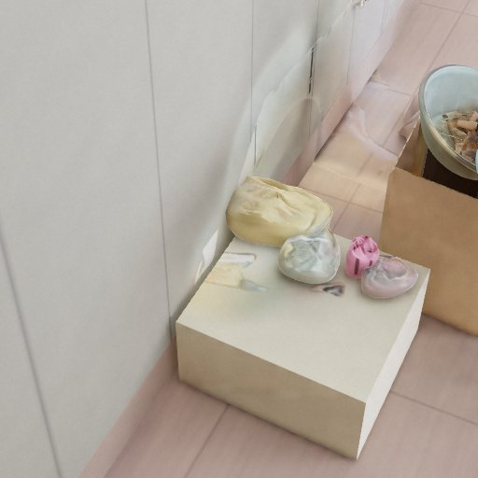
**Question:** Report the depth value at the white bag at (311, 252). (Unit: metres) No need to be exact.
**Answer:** 2.2

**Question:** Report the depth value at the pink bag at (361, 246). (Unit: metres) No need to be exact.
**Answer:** 2.2

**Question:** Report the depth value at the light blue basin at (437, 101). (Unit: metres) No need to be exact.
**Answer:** 2.3

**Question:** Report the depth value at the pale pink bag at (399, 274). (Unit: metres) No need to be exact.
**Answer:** 2.2

